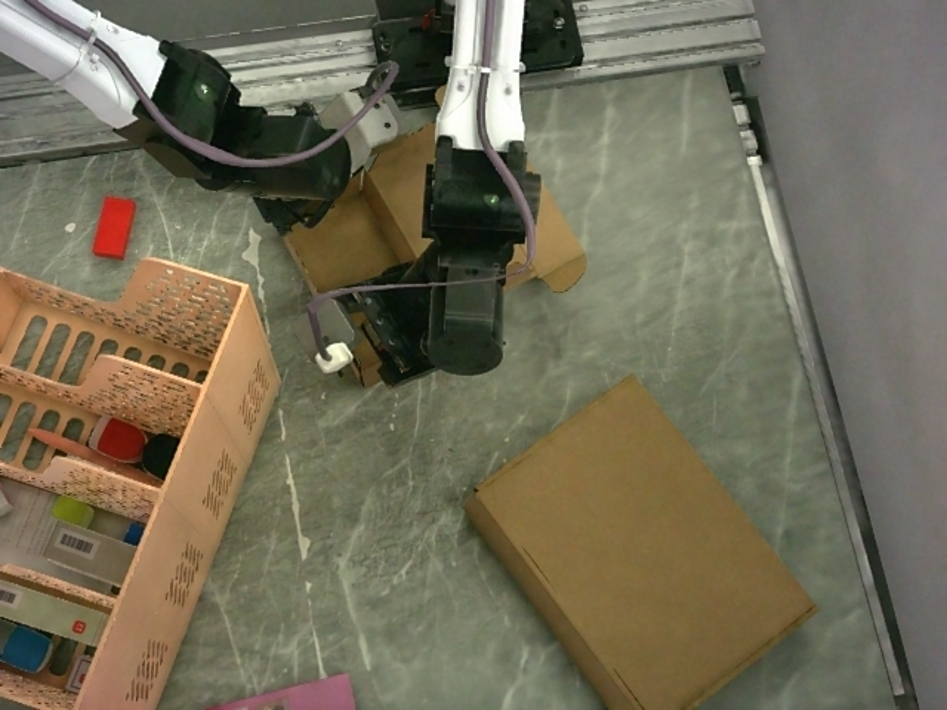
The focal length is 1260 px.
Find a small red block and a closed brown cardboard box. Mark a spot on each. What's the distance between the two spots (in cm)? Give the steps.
Small red block: pixel (120, 216), depth ≈ 121.8 cm
Closed brown cardboard box: pixel (626, 509), depth ≈ 111.7 cm
Difference in the image plane ≈ 54.8 cm
Depth difference = 121.8 - 111.7 = 10.1 cm
Total distance = sqrt(difference in the image plane^2 + depth difference^2) = sqrt(54.8^2 + 10.1^2) = 55.7 cm
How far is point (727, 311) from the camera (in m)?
1.242
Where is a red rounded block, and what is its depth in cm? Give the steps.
Position in the image: (126, 438)
Edges: (112, 458), (126, 421)
Span in pixels = sqrt((126 - 112)^2 + (458 - 421)^2) = 40 px
Real span ≈ 3.5 cm
Depth = focal length * real span / span in pixels = 1260 * 3.5 / 40 = 110.2 cm
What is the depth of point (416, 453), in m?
1.183
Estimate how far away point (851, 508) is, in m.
1.205
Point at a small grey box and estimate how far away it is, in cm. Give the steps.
Position in the image: (107, 565)
Edges: (81, 573), (96, 532)
Span in pixels = sqrt((96 - 81)^2 + (573 - 532)^2) = 44 px
Real span ≈ 3.6 cm
Depth = focal length * real span / span in pixels = 1260 * 3.6 / 44 = 103.1 cm
